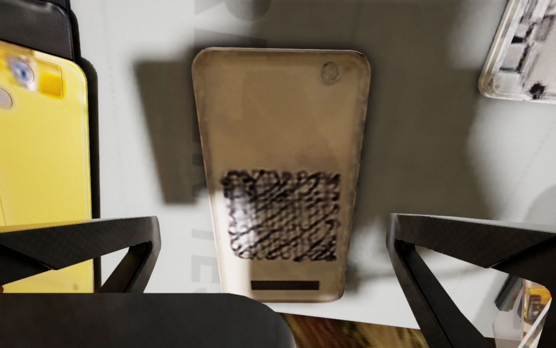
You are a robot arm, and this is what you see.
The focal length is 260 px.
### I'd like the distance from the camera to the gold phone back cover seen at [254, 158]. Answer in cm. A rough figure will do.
12

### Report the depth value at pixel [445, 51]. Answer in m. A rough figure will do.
0.10

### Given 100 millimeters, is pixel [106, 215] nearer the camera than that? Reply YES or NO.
NO.

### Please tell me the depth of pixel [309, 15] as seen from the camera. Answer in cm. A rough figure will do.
10

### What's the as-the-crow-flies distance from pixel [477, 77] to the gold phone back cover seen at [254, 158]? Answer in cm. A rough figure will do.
10

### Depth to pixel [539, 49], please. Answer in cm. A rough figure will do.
10

